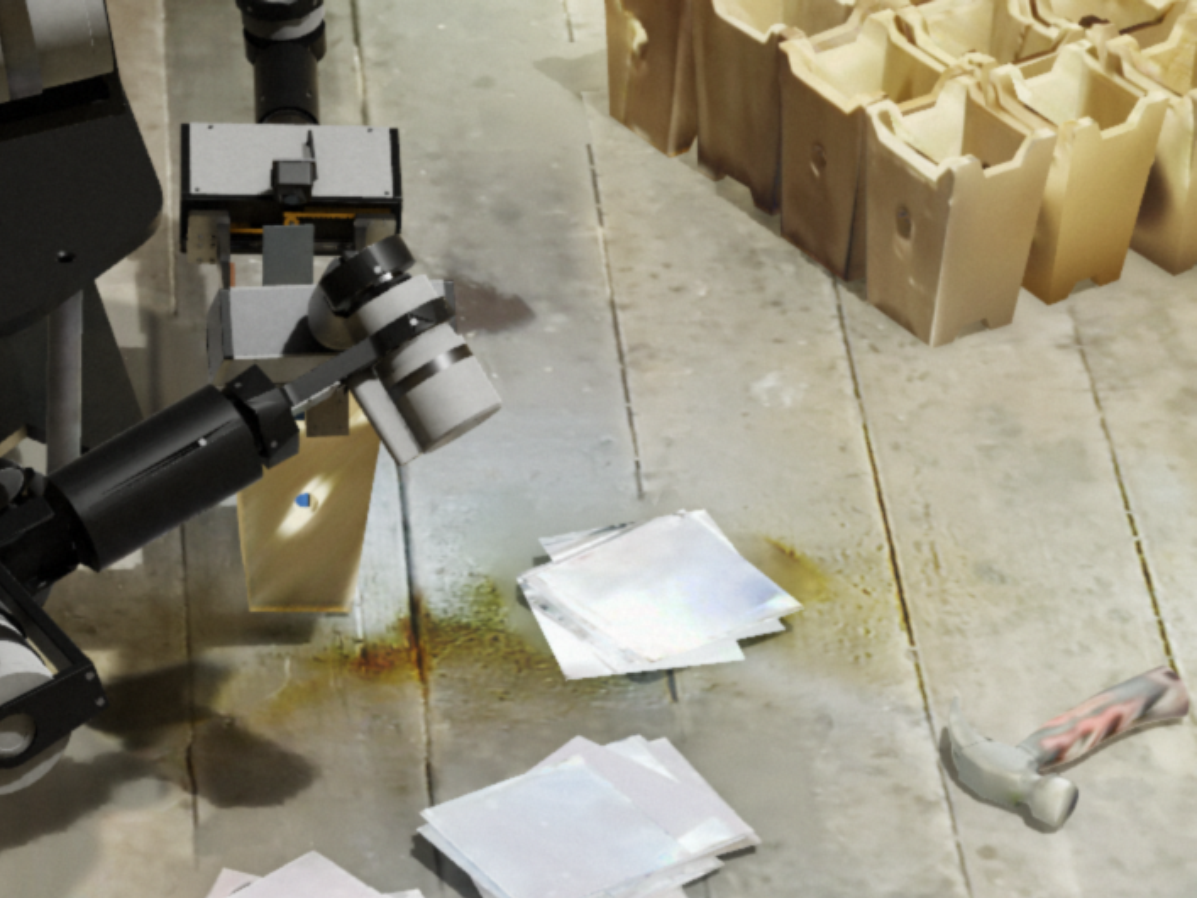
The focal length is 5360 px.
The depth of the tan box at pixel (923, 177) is 364 centimetres.
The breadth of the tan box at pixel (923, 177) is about 12 centimetres.
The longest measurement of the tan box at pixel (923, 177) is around 17 centimetres.
